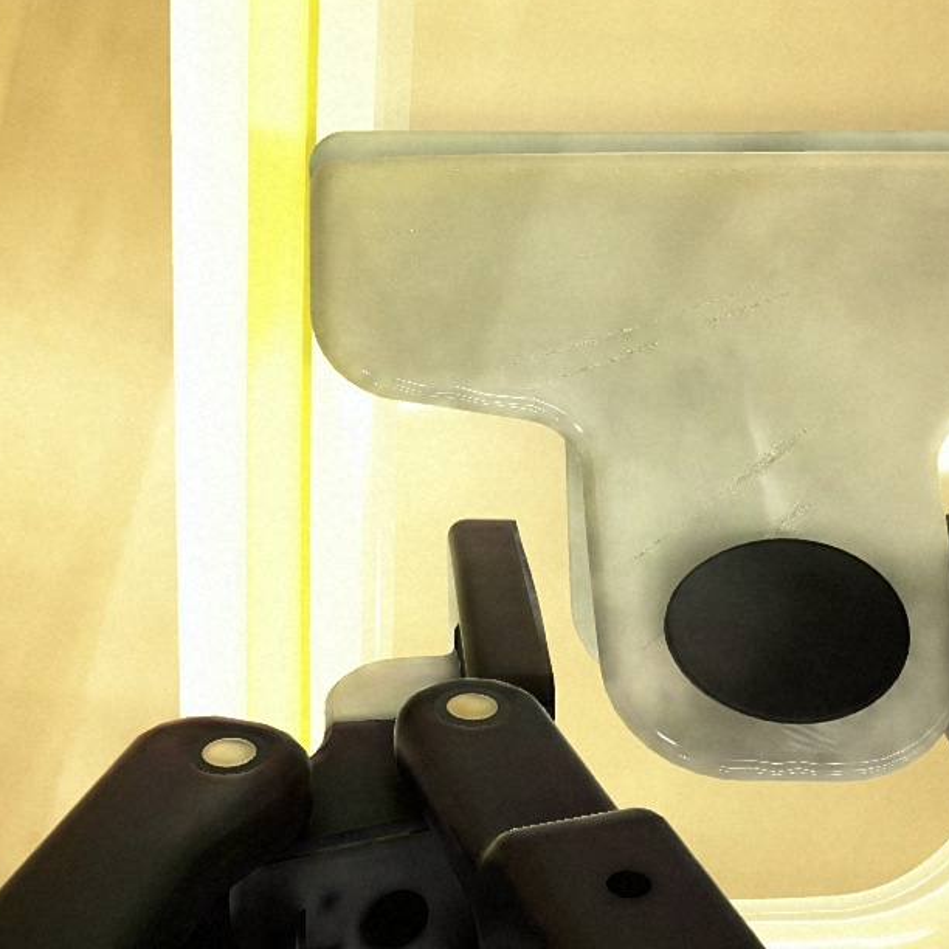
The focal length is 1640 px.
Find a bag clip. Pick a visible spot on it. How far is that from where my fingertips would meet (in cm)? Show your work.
Where the fingertips would meet: pixel (720, 593), depth ≈ 17.4 cm
Bag clip: pixel (793, 548), depth ≈ 15.7 cm
Ahead = object depth − fingertip depth = 15.7 − 17.4 = -1.7 cm
Right of the fingertips ≈ 0.4 cm
Down from the fingertips ≈ -0.6 cm
Straight-line distance = √(ahead² + right² + down²) = √((-1.7)² + 0.4² + (-0.6)²) = 1.8 cm
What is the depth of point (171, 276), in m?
0.193
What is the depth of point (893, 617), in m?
0.156
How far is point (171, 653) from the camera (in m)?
0.212
